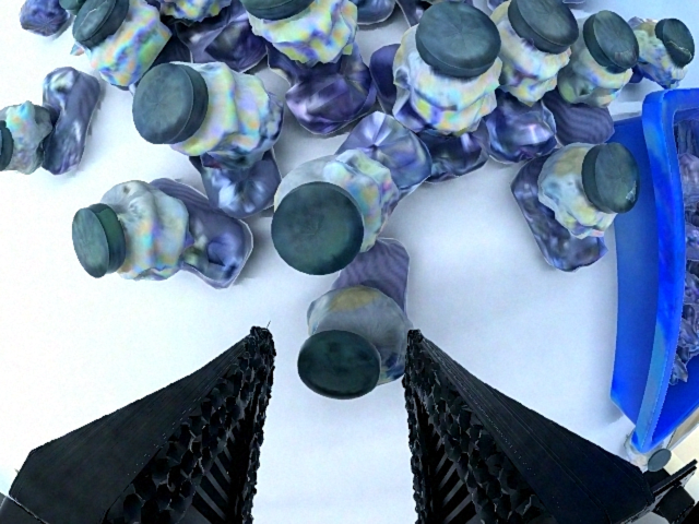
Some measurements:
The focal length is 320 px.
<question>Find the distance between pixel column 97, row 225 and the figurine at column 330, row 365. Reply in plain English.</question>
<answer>Approximately 3.8 inches.</answer>
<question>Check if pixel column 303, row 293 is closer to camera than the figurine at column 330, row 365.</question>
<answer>no</answer>
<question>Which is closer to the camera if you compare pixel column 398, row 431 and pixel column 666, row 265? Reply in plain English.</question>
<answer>Pixel column 666, row 265 sits closer.</answer>
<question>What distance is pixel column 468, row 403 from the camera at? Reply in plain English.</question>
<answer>Around 2.0 inches.</answer>
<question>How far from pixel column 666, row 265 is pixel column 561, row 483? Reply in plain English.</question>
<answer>Somewhere around 6.3 inches.</answer>
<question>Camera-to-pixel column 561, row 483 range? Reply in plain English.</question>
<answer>Pixel column 561, row 483 sits about 1.1 inches away.</answer>
